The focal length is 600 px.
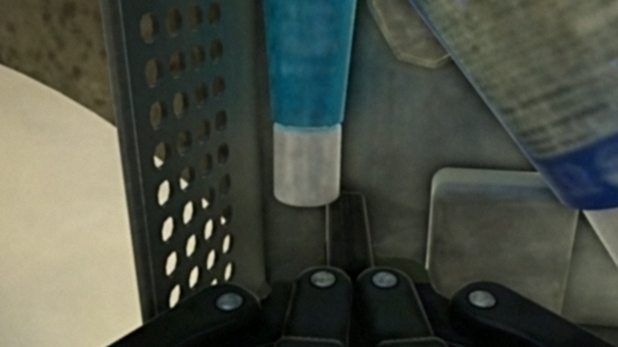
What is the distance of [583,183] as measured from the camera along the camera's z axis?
12.0 cm

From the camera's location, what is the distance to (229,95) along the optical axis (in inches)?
5.70

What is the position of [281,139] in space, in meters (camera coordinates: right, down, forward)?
(-0.007, -0.008, 0.146)

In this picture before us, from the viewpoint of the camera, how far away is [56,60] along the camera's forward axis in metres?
0.171

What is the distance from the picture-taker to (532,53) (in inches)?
4.48

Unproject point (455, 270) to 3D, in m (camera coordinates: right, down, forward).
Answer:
(0.037, 0.025, 0.151)

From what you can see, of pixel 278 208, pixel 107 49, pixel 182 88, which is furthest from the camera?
pixel 278 208

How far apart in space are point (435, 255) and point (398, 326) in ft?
0.155

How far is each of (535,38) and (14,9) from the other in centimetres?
13.8

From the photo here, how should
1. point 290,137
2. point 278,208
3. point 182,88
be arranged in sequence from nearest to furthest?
point 182,88
point 290,137
point 278,208

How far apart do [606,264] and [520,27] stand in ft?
0.268

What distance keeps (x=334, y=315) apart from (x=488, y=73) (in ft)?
0.192

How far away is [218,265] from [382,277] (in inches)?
1.87

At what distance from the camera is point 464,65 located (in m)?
0.128

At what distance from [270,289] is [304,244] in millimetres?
47

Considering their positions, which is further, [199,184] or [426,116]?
[426,116]

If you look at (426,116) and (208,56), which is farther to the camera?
(426,116)

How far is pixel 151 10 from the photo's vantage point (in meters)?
0.110

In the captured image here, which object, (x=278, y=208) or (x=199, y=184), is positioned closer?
(x=199, y=184)

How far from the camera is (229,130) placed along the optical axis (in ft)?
0.480

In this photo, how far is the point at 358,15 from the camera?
0.149m

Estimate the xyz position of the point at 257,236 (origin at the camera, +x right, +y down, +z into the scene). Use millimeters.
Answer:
(-15, 18, 172)

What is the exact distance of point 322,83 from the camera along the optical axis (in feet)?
0.458
